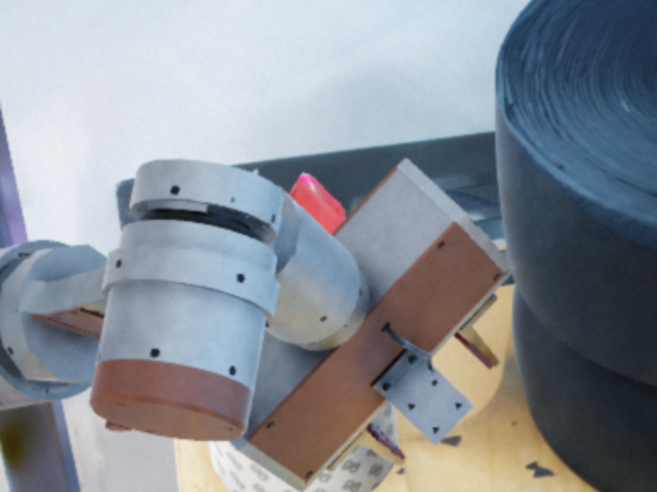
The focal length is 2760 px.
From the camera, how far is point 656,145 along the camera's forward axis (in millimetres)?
1409

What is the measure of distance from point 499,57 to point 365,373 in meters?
0.242

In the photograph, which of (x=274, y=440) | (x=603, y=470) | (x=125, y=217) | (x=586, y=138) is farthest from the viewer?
(x=125, y=217)

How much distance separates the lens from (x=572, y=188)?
1.390 metres

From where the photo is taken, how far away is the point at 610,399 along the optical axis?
1479 millimetres

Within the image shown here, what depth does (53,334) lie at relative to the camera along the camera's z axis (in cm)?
120.7

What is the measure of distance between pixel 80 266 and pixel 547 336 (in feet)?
1.229

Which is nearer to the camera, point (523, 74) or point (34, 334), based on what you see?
point (34, 334)

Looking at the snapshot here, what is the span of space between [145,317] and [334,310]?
5.71 inches

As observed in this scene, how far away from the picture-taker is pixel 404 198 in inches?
50.44

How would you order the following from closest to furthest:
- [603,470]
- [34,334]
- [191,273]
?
[191,273]
[34,334]
[603,470]

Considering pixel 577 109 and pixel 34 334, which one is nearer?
pixel 34 334

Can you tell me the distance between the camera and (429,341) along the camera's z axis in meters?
1.327

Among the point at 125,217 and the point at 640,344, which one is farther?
the point at 125,217

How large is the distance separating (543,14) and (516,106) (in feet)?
0.253

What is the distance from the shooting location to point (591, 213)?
4.514 feet

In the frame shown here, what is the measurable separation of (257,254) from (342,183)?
50.8 cm

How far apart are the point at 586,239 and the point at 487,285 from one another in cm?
8.5

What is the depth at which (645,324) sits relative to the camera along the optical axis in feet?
4.630

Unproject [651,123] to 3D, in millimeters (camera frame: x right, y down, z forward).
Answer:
(166, -63, 1421)

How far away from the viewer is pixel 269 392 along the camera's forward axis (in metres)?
1.273

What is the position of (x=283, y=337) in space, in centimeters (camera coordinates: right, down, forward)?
(-2.0, 4.2, 124.8)

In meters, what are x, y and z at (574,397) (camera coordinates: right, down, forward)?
(0.135, 0.083, 1.506)
